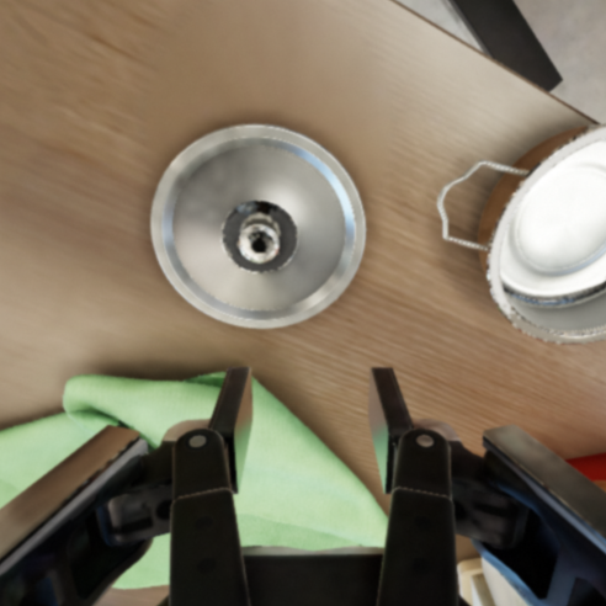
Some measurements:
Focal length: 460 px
Question: I need to know: is the surface at (240, 78) over 10 cm from the camera?
Answer: Yes

Question: How far away from the viewer does the surface at (513, 253) sit?
Answer: Approximately 22.3 cm

Question: How far is the surface at (282, 414) away from the silver pot lid at (281, 213)?
Answer: Approximately 10.8 cm

